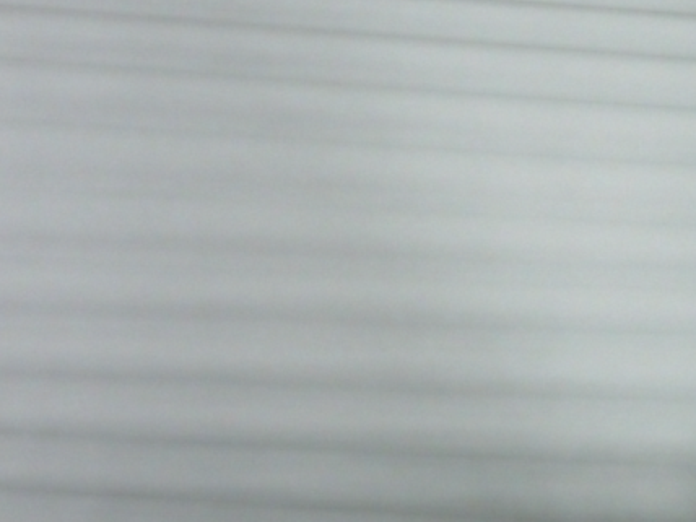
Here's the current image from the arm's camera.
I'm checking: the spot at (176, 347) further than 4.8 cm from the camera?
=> yes
